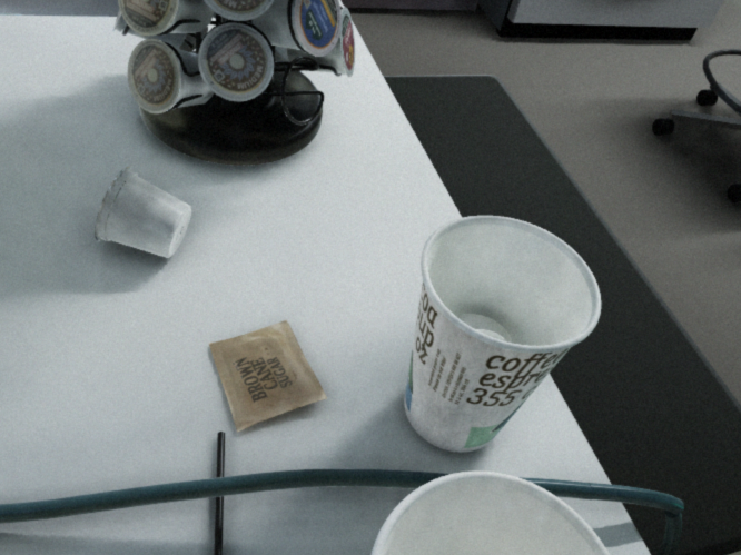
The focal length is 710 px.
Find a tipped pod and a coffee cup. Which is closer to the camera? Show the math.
Tipped pod: pixel (162, 215), depth: about 43.4 cm
Coffee cup: pixel (460, 253), depth: about 37.5 cm
Depths: 37.5 < 43.4
Closer to the camera: coffee cup
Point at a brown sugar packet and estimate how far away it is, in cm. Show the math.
Location: (268, 360)
Opposite edges: (223, 387), (304, 357)
Size in the image = sqrt((304 - 223)^2 + (387 - 357)^2) = 86 px
Real size: about 5.0 cm
Distance = focal length * real size / size in the image = 710 * 5.0 / 86 = 41.3 cm
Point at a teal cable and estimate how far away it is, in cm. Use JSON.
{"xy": [201, 488], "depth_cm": 33.0}
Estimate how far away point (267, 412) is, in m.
0.391
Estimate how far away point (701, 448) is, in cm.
151.7
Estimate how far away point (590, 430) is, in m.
1.496
